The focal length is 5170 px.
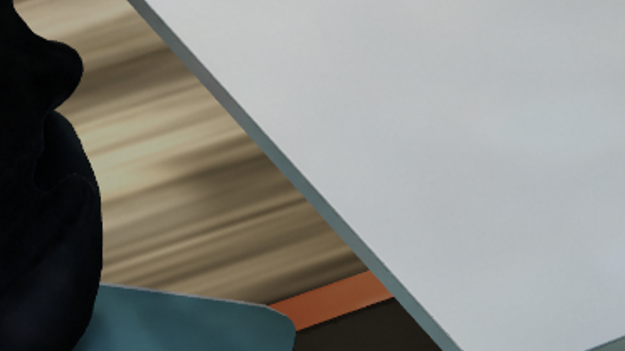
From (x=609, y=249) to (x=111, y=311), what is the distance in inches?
21.17

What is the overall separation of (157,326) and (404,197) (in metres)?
0.359

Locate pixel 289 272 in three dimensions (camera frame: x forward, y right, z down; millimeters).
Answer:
(5280, -23, 100)

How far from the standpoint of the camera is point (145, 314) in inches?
177.70

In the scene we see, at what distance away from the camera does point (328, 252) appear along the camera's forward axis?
17.405 feet

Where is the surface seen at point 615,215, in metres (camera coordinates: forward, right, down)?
(4.216, 0.248, 0.033)

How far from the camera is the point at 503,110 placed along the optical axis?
4.325 m

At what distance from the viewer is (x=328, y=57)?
172.44 inches

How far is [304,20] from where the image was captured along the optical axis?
4420 mm

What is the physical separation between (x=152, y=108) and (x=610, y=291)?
4.661 feet

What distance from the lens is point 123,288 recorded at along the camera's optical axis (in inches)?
178.89

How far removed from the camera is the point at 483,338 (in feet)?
13.437

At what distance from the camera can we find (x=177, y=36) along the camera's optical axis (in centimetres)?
440.4

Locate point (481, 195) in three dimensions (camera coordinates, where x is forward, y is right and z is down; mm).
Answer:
(4236, 138, 17)

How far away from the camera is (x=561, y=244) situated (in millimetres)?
4187

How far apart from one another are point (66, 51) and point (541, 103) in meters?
0.409
